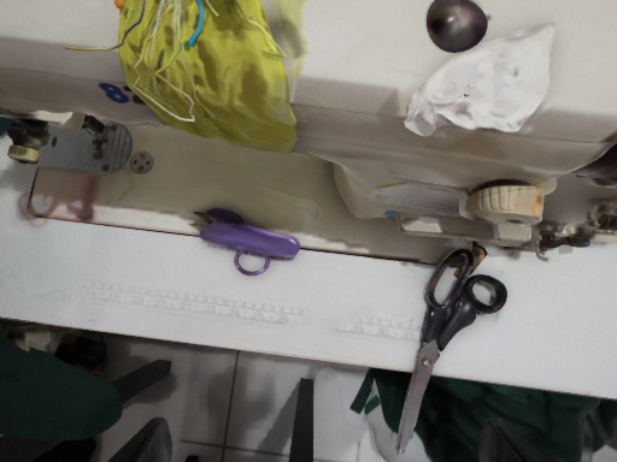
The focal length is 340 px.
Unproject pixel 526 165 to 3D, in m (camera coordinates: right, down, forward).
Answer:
(0.127, -0.038, 0.201)

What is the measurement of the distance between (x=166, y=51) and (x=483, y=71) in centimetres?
14.6

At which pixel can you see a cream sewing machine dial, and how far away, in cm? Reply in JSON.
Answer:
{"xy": [505, 211], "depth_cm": 22.2}

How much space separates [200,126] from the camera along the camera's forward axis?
0.676 ft

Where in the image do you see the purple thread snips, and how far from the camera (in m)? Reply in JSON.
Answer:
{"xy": [234, 226], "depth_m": 0.358}

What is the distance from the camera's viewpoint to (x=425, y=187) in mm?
263

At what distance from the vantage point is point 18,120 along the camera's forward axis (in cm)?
24.9

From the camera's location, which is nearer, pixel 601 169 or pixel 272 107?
pixel 272 107

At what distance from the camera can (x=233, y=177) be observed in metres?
0.38

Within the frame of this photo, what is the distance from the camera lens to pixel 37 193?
1.256ft

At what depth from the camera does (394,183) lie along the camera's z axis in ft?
0.86

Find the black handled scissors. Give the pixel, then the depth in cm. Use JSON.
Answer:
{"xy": [466, 301], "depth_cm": 34.6}

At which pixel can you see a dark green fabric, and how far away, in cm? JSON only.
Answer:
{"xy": [28, 412], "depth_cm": 42.3}

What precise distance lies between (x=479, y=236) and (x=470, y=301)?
0.09 m

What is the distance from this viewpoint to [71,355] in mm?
1071

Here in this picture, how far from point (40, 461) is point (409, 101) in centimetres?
140.3

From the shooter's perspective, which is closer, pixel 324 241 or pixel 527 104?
pixel 527 104

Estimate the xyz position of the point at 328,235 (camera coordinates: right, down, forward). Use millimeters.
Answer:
(21, 5, 370)

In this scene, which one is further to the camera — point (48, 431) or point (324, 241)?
point (48, 431)

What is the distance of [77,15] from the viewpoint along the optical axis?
0.553 feet

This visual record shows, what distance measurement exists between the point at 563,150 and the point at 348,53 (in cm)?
12.4

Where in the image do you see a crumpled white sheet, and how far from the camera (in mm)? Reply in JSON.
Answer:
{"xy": [500, 80], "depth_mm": 153}
